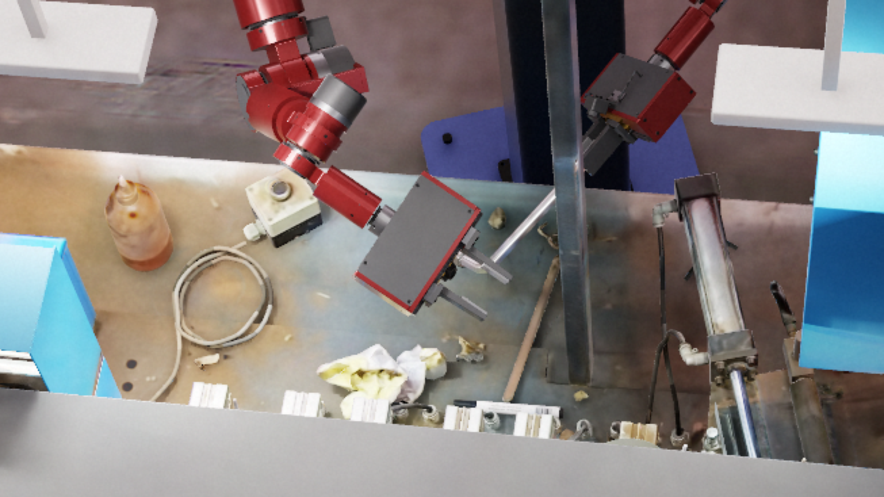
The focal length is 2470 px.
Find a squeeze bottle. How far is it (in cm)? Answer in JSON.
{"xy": [141, 251], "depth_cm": 332.7}
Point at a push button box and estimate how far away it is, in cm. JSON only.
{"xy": [280, 192], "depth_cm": 332.3}
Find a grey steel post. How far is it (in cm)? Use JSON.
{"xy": [554, 14], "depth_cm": 249.1}
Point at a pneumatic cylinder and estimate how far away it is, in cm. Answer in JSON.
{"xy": [719, 312], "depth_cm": 292.3}
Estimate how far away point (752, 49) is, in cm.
242.7
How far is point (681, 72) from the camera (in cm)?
409.8
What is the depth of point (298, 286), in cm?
334.1
